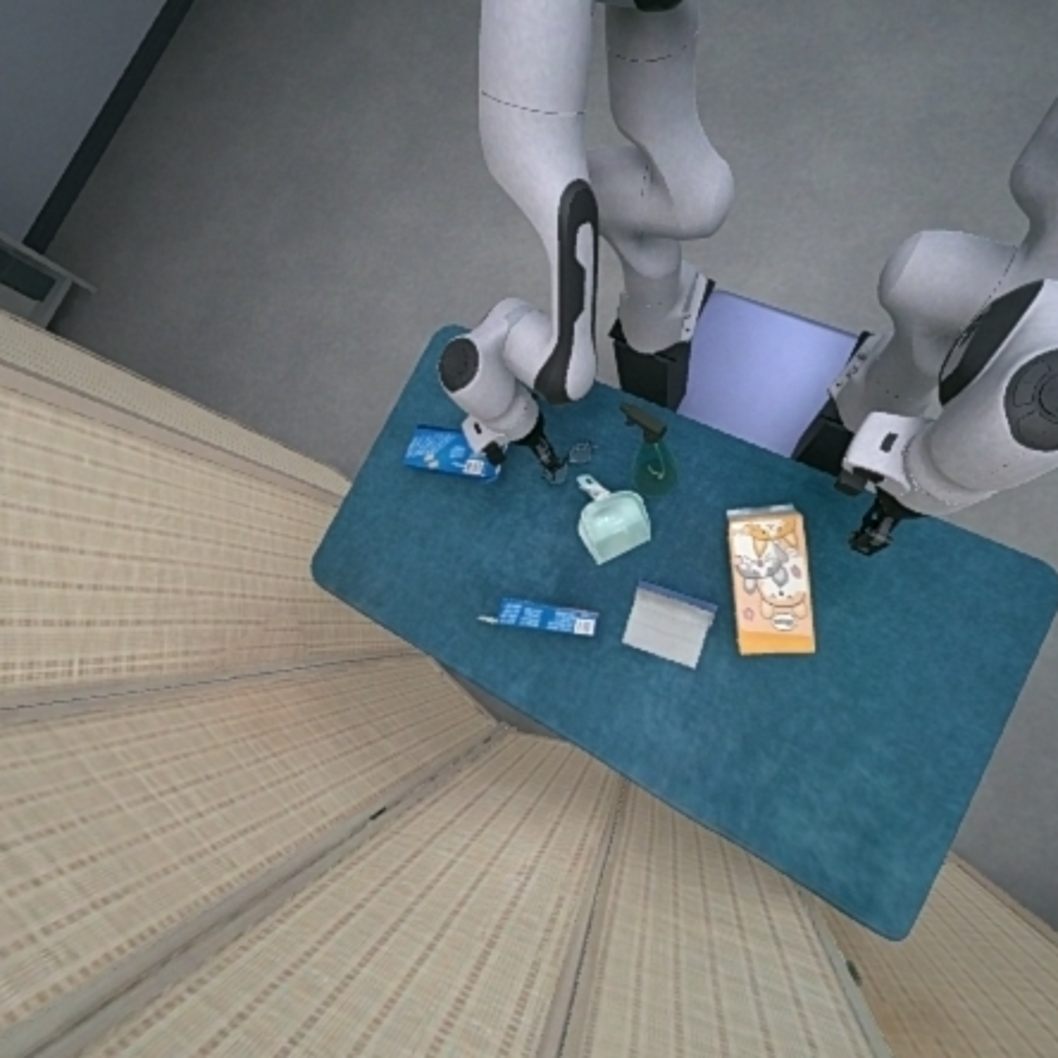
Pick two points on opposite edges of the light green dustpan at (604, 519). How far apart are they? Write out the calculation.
True span ~ 15.0 cm
Opposite edges: (579, 521), (648, 518)
Span in pixels = sqrt((648 - 579)**2 + (521 - 518)**2) = 69 px
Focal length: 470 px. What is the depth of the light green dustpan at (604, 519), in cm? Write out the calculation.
Distance = focal length * true span / span in pixels = 470 * 15.0 / 69 = 102.2 cm
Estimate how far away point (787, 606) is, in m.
0.868
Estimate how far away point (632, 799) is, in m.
1.217
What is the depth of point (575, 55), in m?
0.432
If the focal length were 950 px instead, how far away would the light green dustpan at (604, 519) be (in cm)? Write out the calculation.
Distance = focal length * true span / span in pixels = 950 * 15.0 / 69 = 206.5 cm
